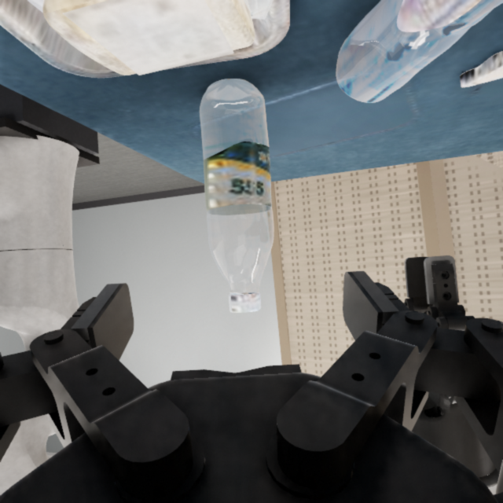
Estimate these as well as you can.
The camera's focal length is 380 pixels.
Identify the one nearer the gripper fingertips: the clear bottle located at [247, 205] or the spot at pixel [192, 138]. the clear bottle located at [247, 205]
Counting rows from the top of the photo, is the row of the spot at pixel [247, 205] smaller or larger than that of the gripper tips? smaller
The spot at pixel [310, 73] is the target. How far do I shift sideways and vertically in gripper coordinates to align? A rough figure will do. right 7 cm and up 11 cm
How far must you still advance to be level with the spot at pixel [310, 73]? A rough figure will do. 26 cm
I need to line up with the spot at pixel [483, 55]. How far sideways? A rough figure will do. right 24 cm
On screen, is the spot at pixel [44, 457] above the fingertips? no
